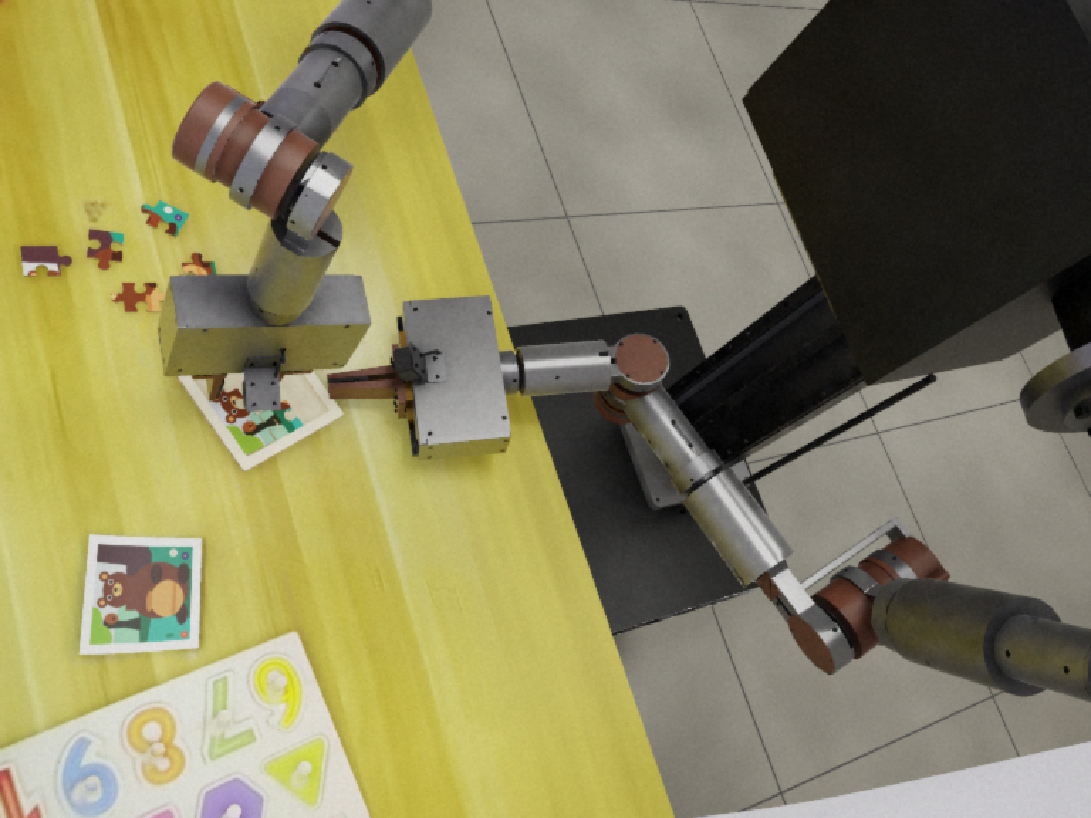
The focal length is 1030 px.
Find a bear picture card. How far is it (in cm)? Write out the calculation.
Position in the image: (148, 575)
Edge pixels: (138, 651), (143, 537)
Span in the image = √((143 - 138)² + (651 - 537)²) = 114 px
Actual span ≈ 9.2 cm
Depth = focal length × actual span / span in the image = 1030 × 9.2 / 114 = 83.1 cm
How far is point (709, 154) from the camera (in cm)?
243.1
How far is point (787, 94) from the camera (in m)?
0.869
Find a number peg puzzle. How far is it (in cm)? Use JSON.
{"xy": [189, 699], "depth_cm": 80.3}
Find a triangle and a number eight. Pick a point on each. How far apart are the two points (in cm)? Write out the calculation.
Triangle: at (301, 769), depth ≈ 80.7 cm
Number eight: at (138, 733), depth ≈ 77.8 cm
Gap across the image ≈ 12.2 cm
Depth gap = 80.7 - 77.8 = 2.9 cm
Distance = √(gap across the image² + depth gap²) = √(12.2² + 2.9²) = 12.5 cm
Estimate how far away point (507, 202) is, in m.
2.112
